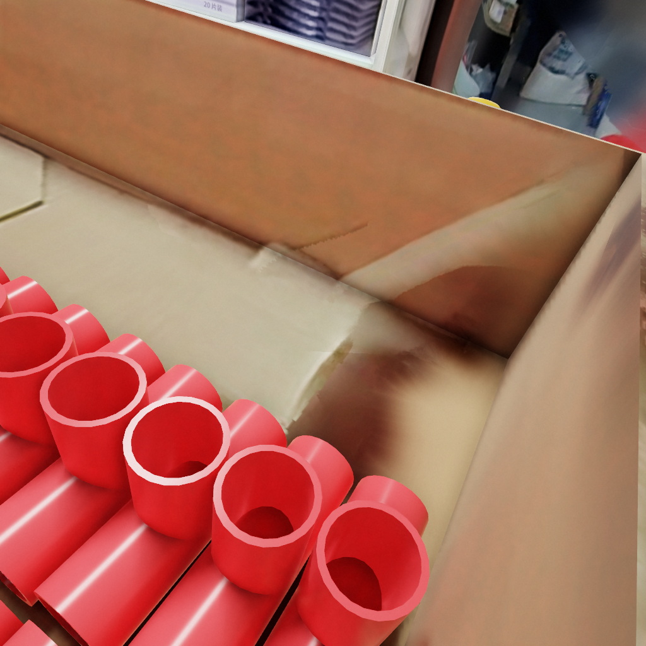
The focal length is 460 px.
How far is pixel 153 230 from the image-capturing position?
0.243 m

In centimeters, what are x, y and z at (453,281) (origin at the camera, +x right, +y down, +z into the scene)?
(6.0, -1.9, 20.8)

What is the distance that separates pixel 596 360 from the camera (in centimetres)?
8.7

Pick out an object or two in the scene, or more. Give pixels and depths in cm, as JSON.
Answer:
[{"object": "red tee", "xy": [388, 565], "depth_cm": 10.8}]

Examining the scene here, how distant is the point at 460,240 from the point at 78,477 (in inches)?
6.44

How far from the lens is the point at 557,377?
10.9 cm

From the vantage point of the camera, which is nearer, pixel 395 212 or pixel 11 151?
pixel 395 212

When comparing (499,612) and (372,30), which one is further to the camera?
(372,30)

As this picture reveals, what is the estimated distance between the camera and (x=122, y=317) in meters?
0.193

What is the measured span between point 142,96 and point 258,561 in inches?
9.13

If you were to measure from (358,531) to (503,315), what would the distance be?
13.4 cm

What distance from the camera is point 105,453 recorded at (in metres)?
0.109

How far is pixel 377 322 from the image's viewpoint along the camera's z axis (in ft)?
0.721

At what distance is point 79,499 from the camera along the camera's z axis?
0.374 ft

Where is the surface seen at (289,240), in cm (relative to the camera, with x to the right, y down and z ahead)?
(-1.8, -4.3, 24.1)

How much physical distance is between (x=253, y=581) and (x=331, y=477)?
0.037 meters

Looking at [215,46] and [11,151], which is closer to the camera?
[215,46]

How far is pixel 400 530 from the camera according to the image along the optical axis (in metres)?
0.099
